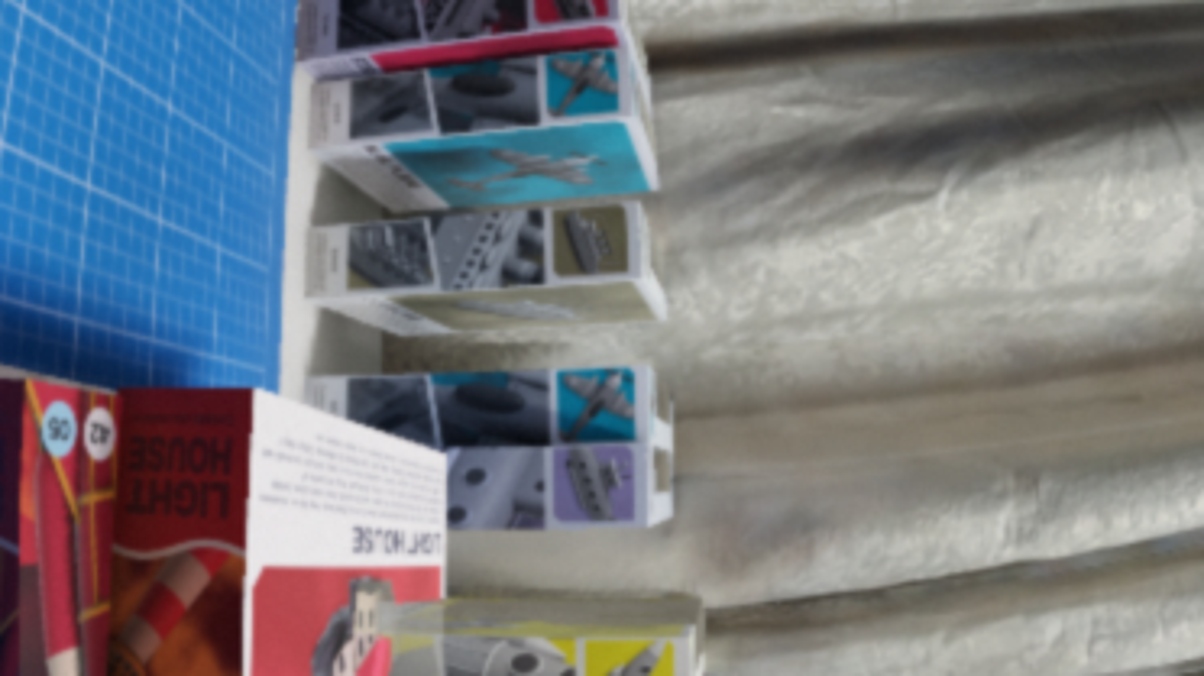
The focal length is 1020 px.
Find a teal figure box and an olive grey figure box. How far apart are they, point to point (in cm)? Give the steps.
Teal figure box: pixel (409, 166), depth ~ 59.0 cm
Olive grey figure box: pixel (587, 240), depth ~ 50.2 cm
Offset across the image ~ 10.0 cm
Depth offset = 59.0 - 50.2 = 8.8 cm
Straight-line distance = sqrt(offset across the image**2 + depth offset**2) = sqrt(10.0**2 + 8.8**2) = 13.3 cm
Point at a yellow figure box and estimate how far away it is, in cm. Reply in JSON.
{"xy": [525, 671], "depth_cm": 44.6}
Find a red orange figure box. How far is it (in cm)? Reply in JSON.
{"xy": [325, 651], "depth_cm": 25.1}
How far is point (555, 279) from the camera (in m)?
0.502
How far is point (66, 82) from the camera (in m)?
0.348
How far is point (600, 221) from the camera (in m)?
0.503
